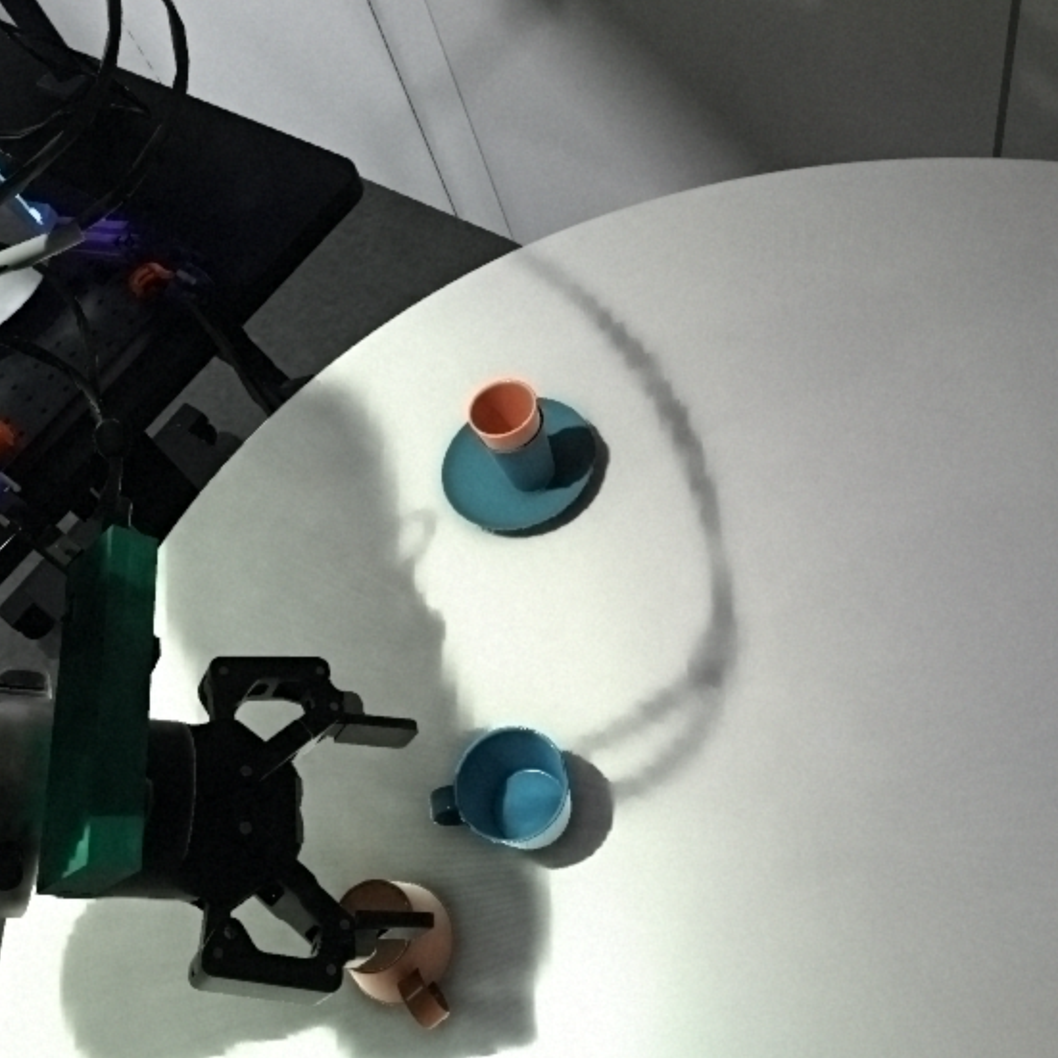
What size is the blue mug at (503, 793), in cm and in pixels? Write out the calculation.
Actual size ≈ 5.8 cm
Edges: (488, 840), (525, 727)
Apparent size = √((525 − 488)² + (840 − 727)²) = 119 px
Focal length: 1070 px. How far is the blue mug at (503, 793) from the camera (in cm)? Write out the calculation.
Depth = focal length × actual size / apparent size = 1070 × 5.8 / 119 = 52.2 cm
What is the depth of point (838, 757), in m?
0.522
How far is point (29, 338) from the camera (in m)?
0.922
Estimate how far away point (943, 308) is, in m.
0.636
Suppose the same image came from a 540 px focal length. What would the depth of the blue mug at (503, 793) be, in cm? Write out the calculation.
Depth = focal length × actual size / apparent size = 540 × 5.8 / 119 = 26.3 cm
